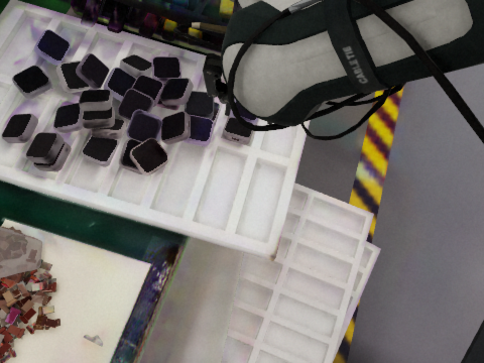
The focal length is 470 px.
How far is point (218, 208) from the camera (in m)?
0.739
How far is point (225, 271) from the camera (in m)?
1.079
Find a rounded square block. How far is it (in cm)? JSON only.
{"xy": [43, 149], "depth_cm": 70.3}
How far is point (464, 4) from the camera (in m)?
0.222
